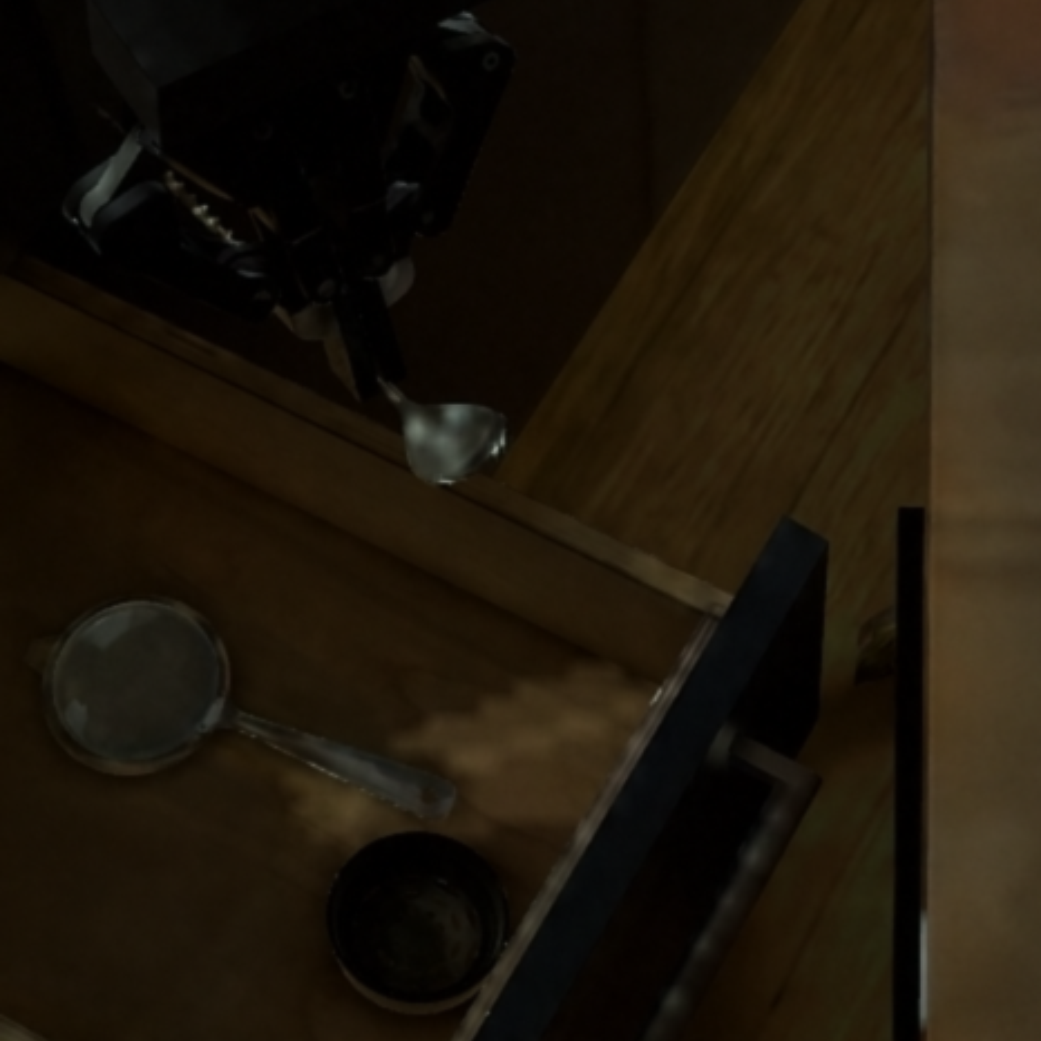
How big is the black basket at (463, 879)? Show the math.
True size ≈ 6.7 cm
Edge pixels: (417, 831), (417, 1013)
Size in pixels = 1013 − 831 = 182 px
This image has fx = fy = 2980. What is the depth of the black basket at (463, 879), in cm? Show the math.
Distance from the camera = focal length × true size / size in pixels = 2980 × 6.7 / 182 = 109.7 cm
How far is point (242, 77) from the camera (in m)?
0.677
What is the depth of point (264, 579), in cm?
118.2
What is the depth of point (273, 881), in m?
1.117
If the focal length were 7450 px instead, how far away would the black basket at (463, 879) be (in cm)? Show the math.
Distance from the camera = focal length × true size / size in pixels = 7450 × 6.7 / 182 = 274.3 cm
